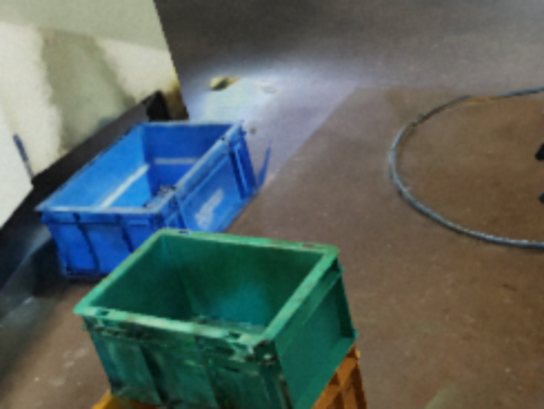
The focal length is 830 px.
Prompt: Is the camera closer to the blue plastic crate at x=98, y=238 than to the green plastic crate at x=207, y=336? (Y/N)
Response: N

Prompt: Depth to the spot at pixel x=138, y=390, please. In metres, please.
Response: That's 1.17 meters.

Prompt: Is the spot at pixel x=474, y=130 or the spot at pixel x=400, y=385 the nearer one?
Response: The spot at pixel x=400, y=385 is closest.

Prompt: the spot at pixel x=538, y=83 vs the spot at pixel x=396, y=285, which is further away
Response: It's the spot at pixel x=538, y=83.

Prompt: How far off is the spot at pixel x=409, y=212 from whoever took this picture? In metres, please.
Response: Around 1.76 meters.

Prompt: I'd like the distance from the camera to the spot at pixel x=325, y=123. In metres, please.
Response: 2.26 meters.

